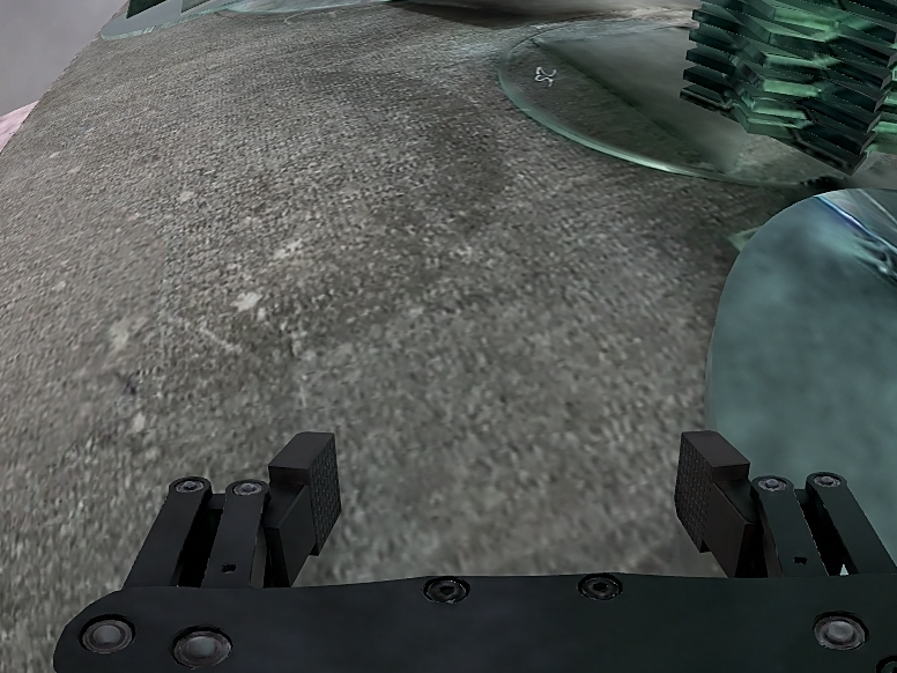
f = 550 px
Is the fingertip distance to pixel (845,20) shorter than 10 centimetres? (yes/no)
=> no
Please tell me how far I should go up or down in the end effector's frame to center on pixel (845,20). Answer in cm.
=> up by 13.4 centimetres
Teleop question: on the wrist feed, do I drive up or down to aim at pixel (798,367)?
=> up
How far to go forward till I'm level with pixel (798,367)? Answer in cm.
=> 1.2 centimetres
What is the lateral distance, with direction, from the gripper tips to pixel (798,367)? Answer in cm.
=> right by 6.8 centimetres
